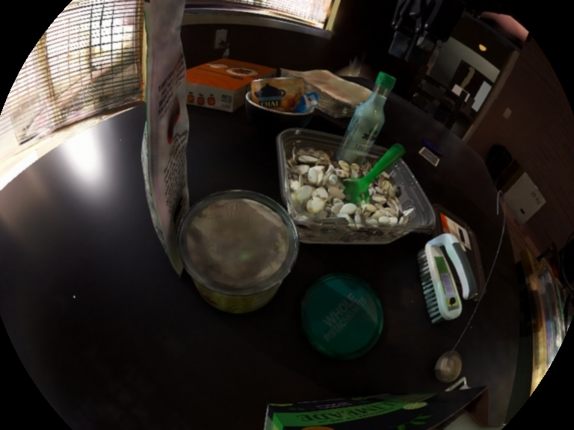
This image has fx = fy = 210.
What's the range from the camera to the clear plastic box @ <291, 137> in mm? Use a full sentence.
From the lens, the clear plastic box @ <291, 137> is about 236 millimetres away.
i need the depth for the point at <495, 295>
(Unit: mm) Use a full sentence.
From the viewpoint of this photo, the point at <495, 295> is 227 millimetres away.
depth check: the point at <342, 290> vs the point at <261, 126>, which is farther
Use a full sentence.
Between the point at <342, 290> and the point at <261, 126>, the object deeper in the scene is the point at <261, 126>.
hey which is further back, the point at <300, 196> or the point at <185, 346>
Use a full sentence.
Comparing the point at <300, 196> with the point at <185, 346>, the object at greater depth is the point at <300, 196>.
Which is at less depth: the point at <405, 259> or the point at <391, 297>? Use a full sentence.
The nearer to the camera, of the point at <405, 259> and the point at <391, 297>, is the point at <391, 297>.
